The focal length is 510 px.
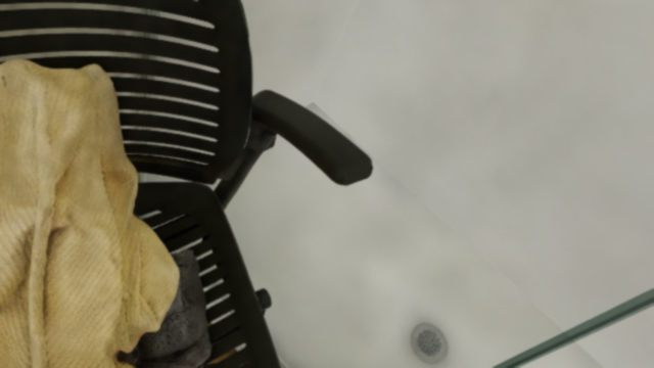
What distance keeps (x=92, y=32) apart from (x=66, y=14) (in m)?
0.273

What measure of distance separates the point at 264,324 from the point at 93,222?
0.299 m

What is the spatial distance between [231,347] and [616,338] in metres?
1.192

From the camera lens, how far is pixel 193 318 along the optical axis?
0.684 m

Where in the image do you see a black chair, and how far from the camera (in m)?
(237,154), 0.678 m

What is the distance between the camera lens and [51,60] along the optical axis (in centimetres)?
53.7

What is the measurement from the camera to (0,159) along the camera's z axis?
0.477 meters

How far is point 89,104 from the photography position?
525 millimetres

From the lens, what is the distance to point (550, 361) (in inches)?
57.27

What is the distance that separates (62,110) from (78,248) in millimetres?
135

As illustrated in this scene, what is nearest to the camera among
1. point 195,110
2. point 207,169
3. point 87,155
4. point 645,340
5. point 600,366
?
point 87,155

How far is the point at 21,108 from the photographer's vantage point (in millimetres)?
465

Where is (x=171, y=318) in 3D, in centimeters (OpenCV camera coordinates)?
(-19.8, 17.0, 65.3)

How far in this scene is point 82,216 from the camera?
0.520 meters

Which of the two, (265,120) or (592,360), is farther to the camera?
(592,360)

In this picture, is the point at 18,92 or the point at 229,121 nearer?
the point at 18,92

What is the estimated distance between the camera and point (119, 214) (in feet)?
1.859

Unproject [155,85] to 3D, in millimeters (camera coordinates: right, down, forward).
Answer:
(-198, -114, 595)
